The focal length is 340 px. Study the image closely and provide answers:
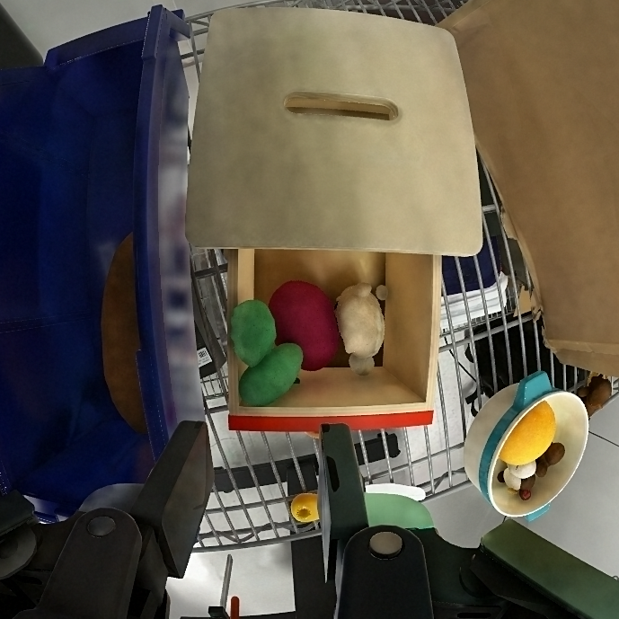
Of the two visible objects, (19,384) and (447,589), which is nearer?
(447,589)

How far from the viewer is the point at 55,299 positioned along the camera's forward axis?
7.86 inches

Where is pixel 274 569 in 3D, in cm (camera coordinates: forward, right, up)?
(105.7, -12.9, -103.5)

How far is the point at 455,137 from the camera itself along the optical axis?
154 mm

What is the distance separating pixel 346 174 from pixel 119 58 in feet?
0.655

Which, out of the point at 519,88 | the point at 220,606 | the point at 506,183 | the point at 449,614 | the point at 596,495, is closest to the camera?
the point at 449,614

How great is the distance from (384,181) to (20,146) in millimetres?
237

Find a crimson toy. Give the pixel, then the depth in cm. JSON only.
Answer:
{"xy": [306, 322], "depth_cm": 20.1}

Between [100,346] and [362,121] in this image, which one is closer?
[362,121]

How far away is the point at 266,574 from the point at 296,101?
4.901 feet

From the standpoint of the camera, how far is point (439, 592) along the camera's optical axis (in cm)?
3.5

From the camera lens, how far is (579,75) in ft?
0.485

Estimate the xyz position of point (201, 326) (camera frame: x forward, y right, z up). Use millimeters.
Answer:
(751, -249, -40)

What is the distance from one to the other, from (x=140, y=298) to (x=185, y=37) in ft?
0.606

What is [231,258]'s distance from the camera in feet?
0.533

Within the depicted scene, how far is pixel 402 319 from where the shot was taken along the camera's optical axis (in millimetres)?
218

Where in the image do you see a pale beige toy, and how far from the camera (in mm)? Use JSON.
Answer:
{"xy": [364, 345], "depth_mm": 213}

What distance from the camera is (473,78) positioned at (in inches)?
9.05

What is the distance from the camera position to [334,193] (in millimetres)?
151
